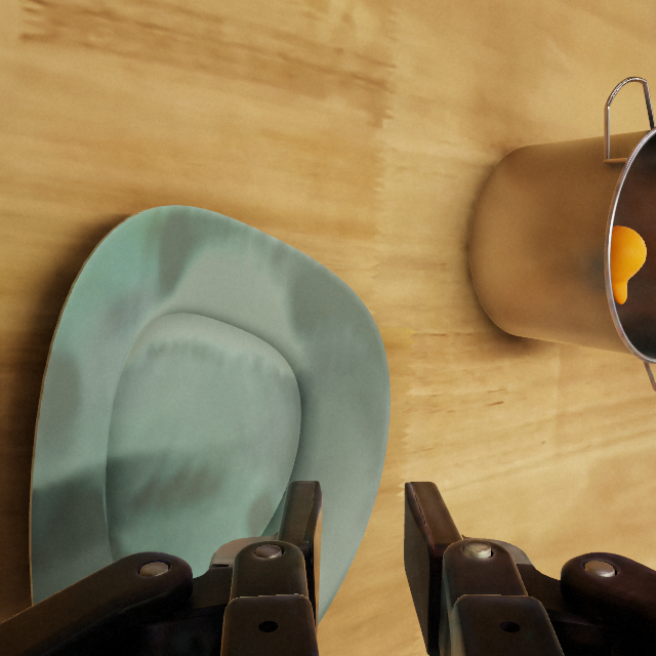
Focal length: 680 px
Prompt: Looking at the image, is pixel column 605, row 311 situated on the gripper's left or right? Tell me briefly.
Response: Right.

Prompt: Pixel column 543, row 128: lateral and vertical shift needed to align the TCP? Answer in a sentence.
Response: Adjust 9.4cm right and 12.0cm up.

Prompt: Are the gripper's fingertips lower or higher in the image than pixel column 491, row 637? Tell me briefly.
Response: In the image, the gripper's fingertips appear higher than pixel column 491, row 637.

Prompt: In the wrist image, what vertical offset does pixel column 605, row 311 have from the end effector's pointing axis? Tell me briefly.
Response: Around 4.0cm up, I think.

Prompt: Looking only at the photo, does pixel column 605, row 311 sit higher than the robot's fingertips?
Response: Yes.

